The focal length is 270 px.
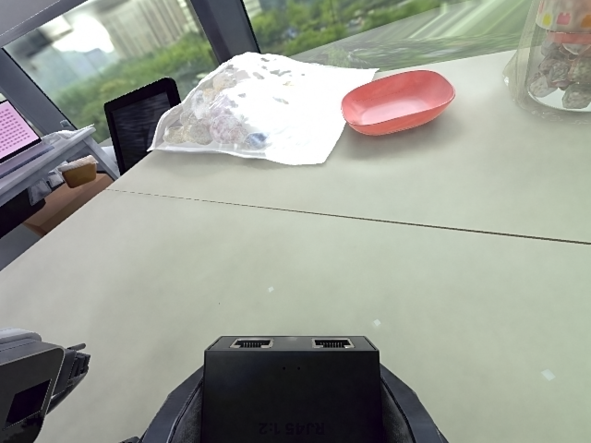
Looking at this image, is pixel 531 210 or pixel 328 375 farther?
pixel 531 210

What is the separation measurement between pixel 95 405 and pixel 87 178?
1637mm

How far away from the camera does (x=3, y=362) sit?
0.094 meters

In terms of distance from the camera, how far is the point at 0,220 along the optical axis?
4.192 ft

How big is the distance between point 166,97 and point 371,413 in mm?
1033

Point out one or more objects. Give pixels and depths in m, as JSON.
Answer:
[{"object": "pink bowl", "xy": [385, 96], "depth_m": 0.425}]

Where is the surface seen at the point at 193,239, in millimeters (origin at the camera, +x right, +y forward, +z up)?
(-127, 333, -22)

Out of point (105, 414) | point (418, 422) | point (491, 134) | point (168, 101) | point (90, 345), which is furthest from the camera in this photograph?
point (168, 101)

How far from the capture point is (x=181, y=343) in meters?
0.235

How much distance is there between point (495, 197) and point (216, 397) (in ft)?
0.897

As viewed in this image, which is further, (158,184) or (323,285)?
(158,184)

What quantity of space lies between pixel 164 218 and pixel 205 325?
20.6cm

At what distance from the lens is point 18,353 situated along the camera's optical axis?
0.102 m

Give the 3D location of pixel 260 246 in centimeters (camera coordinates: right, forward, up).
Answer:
(-3.7, 28.9, -2.7)

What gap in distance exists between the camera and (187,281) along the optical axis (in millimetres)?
285

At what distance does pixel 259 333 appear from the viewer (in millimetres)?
220

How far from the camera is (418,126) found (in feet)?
1.176

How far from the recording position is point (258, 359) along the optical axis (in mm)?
84
